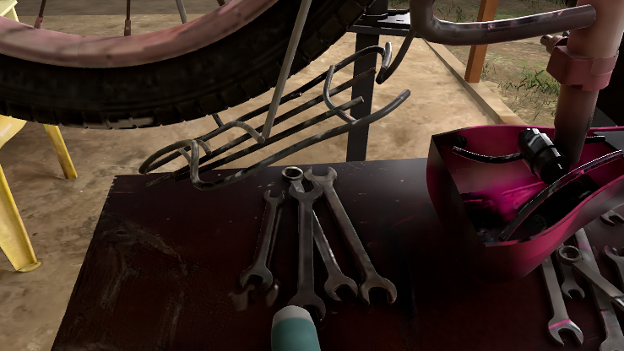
From this vantage point, how far off is the upturned pink bicycle at [574, 171] (cm)? A rough figure will do. 33
If you stretched a string from point [588, 118] straight to the upturned pink bicycle at [574, 171], how long would it be (cm)? A rough figure will do. 4
Please compute the straight-line distance between point [463, 254] and the combination wrench at [334, 275]. Answer in cm. A rough figure will do. 9
